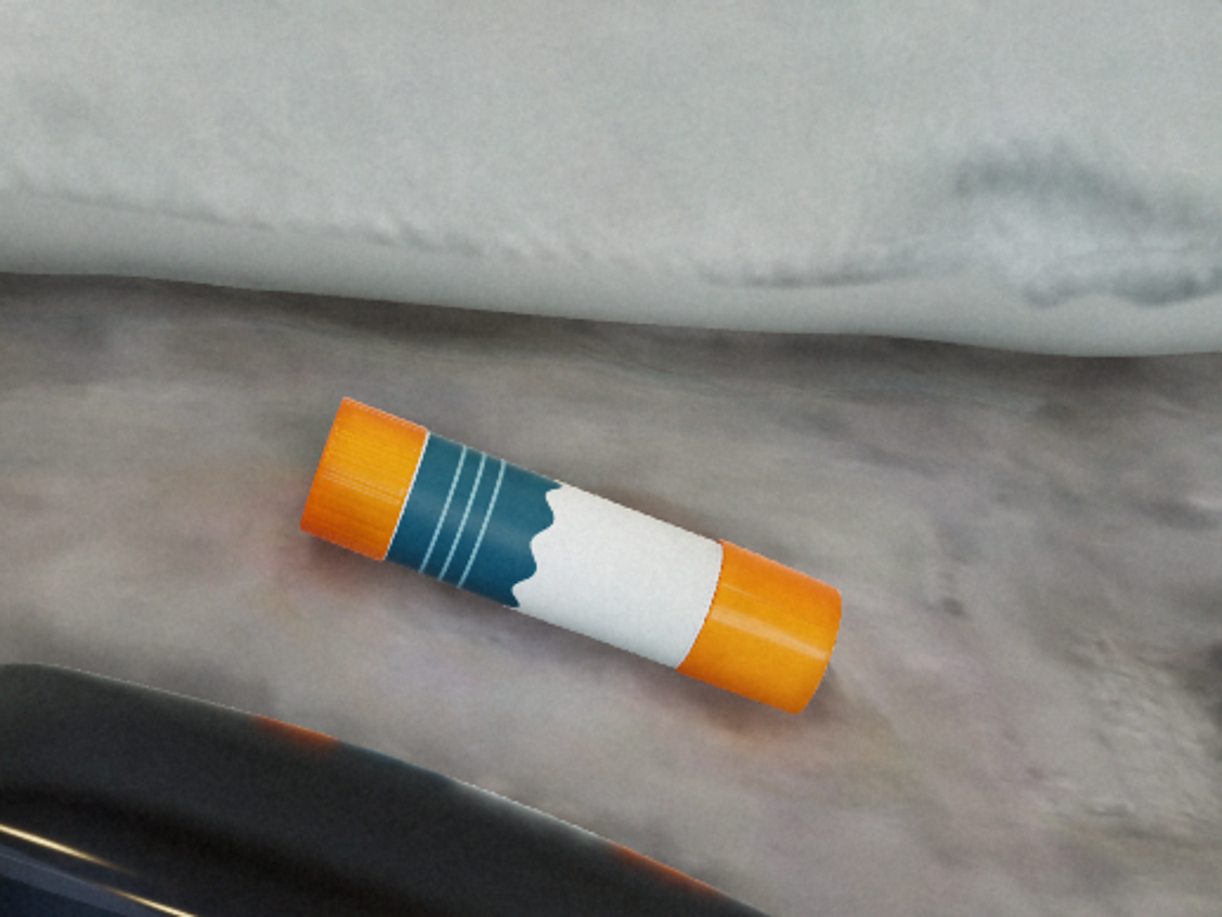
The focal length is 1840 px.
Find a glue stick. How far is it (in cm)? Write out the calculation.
Position in the image: (374, 478)
Endpoints: (319, 462), (706, 612)
Size in pixels = √((706 - 319)² + (612 - 462)²) = 415 px
True size ≈ 7.8 cm
Distance from the camera = focal length · true size / size in pixels = 1840 · 7.8 / 415 = 34.6 cm
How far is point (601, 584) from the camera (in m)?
0.349
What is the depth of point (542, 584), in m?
0.350
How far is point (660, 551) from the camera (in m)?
0.351
